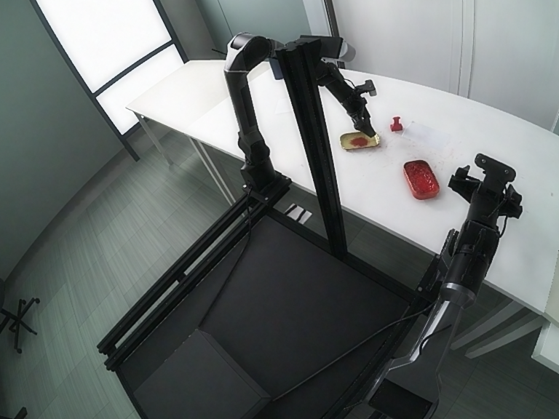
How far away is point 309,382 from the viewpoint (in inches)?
20.12

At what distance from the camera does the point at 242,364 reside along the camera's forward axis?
0.573 meters

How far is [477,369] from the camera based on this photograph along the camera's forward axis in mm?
880

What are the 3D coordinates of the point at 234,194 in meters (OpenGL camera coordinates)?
(-0.270, 0.090, -1.641)

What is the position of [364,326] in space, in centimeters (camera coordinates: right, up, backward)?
(19.0, -26.2, -55.8)

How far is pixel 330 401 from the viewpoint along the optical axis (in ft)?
1.552

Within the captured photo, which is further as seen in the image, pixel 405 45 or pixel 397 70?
pixel 397 70

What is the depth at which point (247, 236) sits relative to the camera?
2.642ft

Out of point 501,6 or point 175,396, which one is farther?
point 501,6

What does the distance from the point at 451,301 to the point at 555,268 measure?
490 mm

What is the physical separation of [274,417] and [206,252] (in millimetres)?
1359

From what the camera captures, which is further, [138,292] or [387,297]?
[138,292]

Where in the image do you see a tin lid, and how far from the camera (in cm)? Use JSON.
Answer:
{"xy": [353, 142], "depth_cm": 89.0}

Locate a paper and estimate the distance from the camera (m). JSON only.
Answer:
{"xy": [412, 132], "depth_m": 0.845}

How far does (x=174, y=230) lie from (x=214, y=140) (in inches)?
41.89

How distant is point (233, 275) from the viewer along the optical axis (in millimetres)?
736

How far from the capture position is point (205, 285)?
0.738m

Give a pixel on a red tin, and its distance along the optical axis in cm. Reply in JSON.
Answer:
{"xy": [424, 178], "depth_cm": 71.4}

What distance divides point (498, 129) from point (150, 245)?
221.6 centimetres

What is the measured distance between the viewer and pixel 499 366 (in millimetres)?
840
